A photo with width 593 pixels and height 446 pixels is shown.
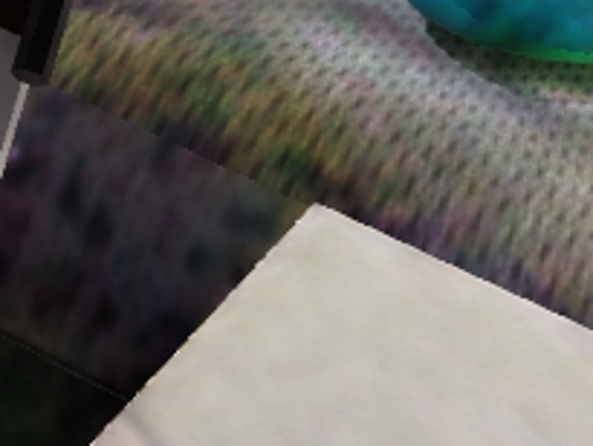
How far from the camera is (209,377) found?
2.070 feet

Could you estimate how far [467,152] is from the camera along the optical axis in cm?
95.7

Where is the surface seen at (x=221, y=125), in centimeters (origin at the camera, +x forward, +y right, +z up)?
(92.6, -4.1, 5.2)

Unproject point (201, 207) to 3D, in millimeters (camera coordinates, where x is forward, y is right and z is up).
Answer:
(908, -51, 8)

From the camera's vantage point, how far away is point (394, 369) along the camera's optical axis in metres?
0.686

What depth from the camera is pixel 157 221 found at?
91.5 centimetres

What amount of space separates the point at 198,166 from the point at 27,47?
0.495 m

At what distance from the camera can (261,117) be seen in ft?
3.068

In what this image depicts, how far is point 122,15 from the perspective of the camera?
0.975 metres

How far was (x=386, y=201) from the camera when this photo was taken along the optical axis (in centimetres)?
91.2

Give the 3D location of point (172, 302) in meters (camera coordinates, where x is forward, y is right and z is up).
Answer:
(0.928, -0.067, -0.043)

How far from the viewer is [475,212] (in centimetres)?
91.8

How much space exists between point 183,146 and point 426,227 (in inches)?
5.32

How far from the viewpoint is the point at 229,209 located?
90.6cm
